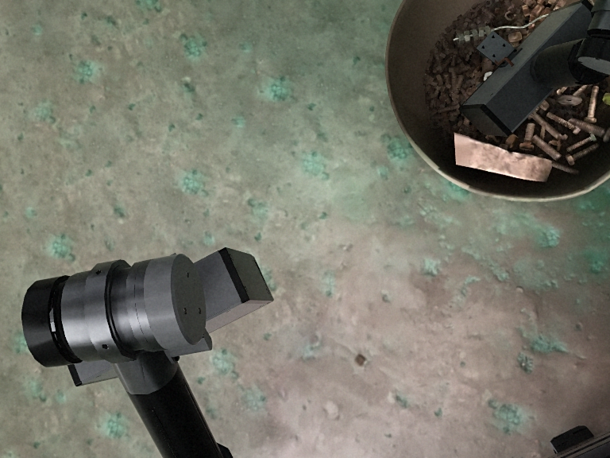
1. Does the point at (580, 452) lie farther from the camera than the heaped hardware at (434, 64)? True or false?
false
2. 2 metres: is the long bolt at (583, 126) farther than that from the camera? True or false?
false
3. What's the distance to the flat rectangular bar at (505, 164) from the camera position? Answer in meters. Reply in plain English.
It's roughly 0.920 metres from the lens.
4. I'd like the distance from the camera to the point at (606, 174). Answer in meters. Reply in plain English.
Looks like 0.852 metres.
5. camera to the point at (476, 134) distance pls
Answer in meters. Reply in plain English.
The point at (476, 134) sits about 0.959 metres away.
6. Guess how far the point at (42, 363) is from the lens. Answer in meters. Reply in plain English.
Close to 0.388 metres.
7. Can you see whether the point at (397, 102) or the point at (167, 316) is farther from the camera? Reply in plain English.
the point at (397, 102)
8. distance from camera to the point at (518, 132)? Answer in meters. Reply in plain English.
Around 0.946 metres.
